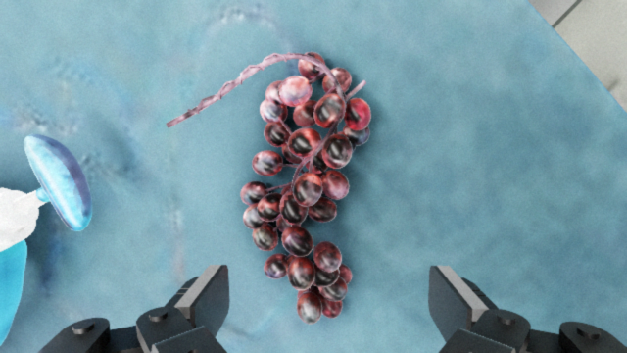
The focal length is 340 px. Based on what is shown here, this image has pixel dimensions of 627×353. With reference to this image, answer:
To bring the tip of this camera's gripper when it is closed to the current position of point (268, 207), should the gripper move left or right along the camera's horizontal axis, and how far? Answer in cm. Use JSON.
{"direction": "left", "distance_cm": 3.2}

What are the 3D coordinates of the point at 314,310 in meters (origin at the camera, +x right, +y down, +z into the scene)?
(0.001, 0.080, 0.202)

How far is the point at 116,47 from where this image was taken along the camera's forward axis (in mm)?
211

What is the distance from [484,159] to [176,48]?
0.673 ft

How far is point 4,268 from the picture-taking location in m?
0.194

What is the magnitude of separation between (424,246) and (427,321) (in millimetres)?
53

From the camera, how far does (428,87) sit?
0.207 metres

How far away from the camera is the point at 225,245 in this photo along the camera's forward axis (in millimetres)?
226

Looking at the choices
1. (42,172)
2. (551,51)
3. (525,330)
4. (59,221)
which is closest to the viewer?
(525,330)

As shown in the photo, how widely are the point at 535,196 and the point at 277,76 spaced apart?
0.590 ft

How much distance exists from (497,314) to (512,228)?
143mm

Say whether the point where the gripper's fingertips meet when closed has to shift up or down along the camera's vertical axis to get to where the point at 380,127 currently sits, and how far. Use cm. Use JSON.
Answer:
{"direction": "up", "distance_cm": 7.7}

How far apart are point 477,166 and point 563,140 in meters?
0.054

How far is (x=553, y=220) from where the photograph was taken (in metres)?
0.215

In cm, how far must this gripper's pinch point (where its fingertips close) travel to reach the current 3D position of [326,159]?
6.1

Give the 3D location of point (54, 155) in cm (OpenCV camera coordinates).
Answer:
(-13.6, -1.1, 17.6)

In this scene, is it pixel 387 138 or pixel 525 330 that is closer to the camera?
pixel 525 330

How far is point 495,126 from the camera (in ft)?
0.684

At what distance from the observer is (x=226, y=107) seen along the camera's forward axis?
0.700 ft

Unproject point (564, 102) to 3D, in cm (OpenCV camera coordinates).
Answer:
(15.3, -4.5, 20.5)

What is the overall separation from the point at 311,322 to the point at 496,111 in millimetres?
172

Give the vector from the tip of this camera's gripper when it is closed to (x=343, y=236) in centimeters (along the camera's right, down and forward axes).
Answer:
(1.3, -0.6, 7.3)

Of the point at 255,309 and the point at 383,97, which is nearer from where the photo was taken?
the point at 383,97

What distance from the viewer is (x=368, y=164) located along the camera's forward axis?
215 millimetres

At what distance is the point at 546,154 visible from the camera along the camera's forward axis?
21.0 centimetres

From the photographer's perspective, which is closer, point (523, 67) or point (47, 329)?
point (523, 67)

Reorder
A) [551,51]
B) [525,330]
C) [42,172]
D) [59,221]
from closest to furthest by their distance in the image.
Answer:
[525,330] → [42,172] → [551,51] → [59,221]
